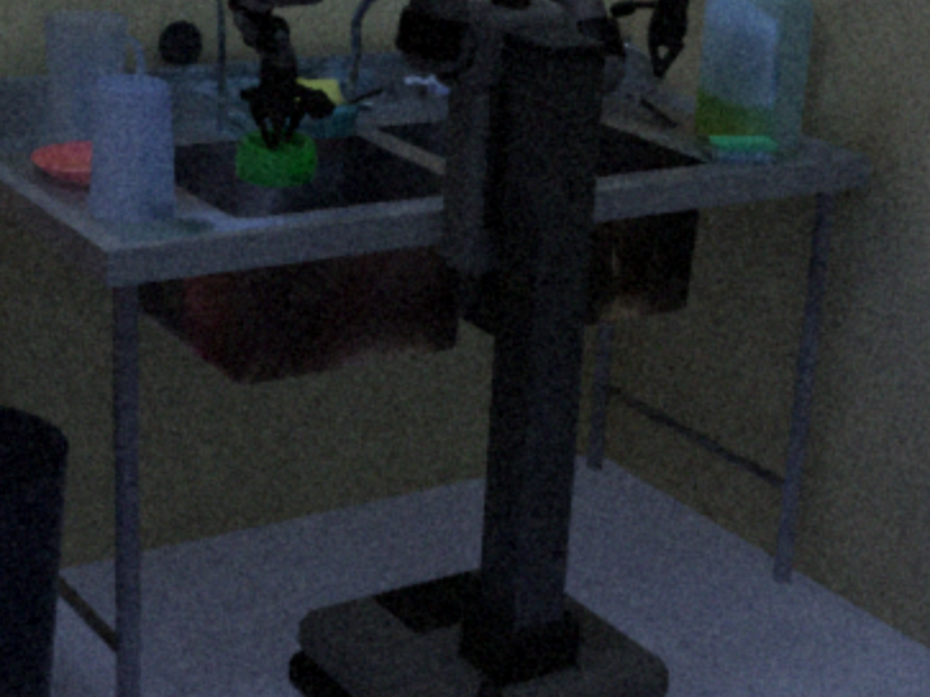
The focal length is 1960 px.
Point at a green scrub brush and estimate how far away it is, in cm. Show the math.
Position in the image: (764, 147)
Edge pixels: (702, 149), (775, 149)
Size in pixels = 775 − 702 = 73 px
Physical size ≈ 13.6 cm
Distance = focal length × physical size ÷ size in pixels = 1960 × 13.6 ÷ 73 = 365.2 cm
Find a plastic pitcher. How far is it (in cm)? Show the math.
Position in the image: (139, 172)
Edge pixels: (131, 74), (131, 222)
Size in pixels = 222 − 74 = 148 px
Physical size ≈ 22.8 cm
Distance = focal length × physical size ÷ size in pixels = 1960 × 22.8 ÷ 148 = 301.9 cm
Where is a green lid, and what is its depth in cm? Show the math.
Position in the image: (254, 170)
Edge pixels: (236, 158), (317, 158)
Size in pixels = 317 − 236 = 81 px
Physical size ≈ 12.6 cm
Distance = focal length × physical size ÷ size in pixels = 1960 × 12.6 ÷ 81 = 304.9 cm
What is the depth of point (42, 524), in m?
2.929
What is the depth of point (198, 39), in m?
3.628
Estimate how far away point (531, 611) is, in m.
3.144
